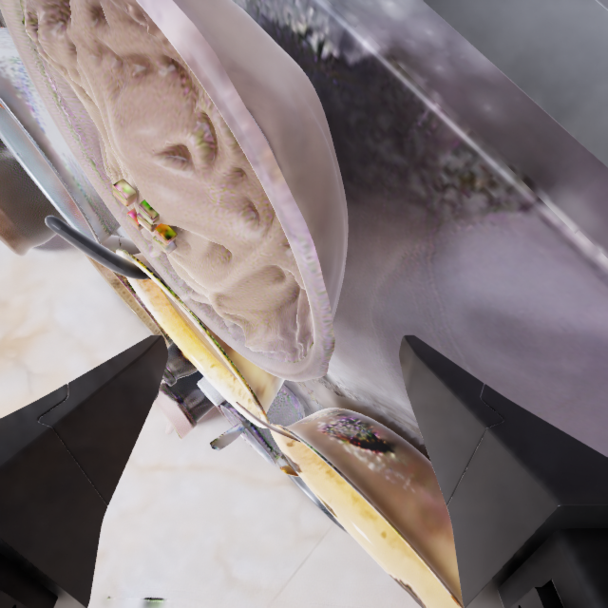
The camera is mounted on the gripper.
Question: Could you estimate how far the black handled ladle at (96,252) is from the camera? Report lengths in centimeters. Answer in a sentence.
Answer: The depth of the black handled ladle at (96,252) is 27.4 centimeters.

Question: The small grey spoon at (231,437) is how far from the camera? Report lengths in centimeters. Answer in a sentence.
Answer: The small grey spoon at (231,437) appears at a camera distance of 41.7 centimeters.

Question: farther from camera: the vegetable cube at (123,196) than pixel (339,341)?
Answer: no

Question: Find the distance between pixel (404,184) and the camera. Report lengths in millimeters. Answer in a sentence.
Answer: Measured from the camera, pixel (404,184) is 149 millimeters away.

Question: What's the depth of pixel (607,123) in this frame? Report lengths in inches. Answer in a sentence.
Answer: Pixel (607,123) has a depth from the camera of 21.5 inches.

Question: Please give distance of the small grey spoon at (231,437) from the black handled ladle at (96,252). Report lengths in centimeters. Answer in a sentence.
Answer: The estimated distance from the black handled ladle at (96,252) to the small grey spoon at (231,437) is 24.6 centimeters.

